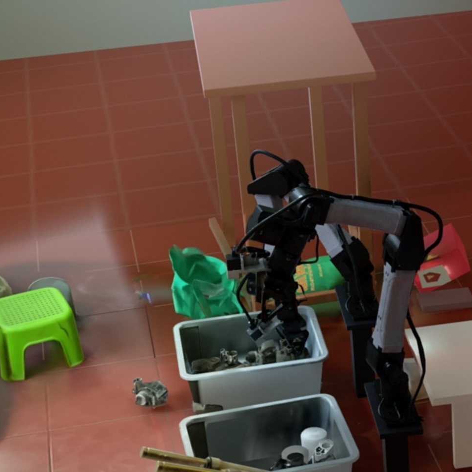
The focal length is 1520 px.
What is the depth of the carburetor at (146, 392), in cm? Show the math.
Real size ≈ 9.8 cm
Edge pixels: (132, 390), (168, 397)
Apparent size = √((168 − 132)² + (397 − 390)²) = 37 px
Distance = focal length × real size ÷ apparent size = 1520 × 9.8 ÷ 37 = 402.6 cm
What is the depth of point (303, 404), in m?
3.66
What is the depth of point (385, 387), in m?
3.33
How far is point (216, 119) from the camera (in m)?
4.61
